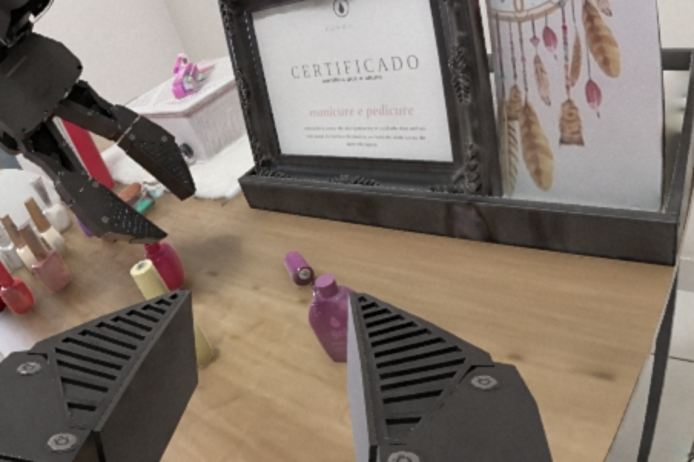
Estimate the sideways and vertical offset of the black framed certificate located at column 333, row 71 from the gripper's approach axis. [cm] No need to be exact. right: 2cm, up: 9cm
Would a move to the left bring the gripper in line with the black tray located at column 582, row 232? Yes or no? no
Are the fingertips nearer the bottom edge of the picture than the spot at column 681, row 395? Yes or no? no
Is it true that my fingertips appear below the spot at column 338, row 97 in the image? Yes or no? yes
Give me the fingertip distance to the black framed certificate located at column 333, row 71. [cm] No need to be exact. roughly 34cm
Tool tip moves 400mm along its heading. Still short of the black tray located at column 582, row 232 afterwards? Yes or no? no
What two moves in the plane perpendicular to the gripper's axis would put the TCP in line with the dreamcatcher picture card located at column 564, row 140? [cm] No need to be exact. right: 18cm, up: 4cm
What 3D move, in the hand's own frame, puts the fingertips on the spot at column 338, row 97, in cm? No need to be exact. right: 3cm, up: 7cm, forward: 33cm
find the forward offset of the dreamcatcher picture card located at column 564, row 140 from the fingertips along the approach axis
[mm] roughly 216mm
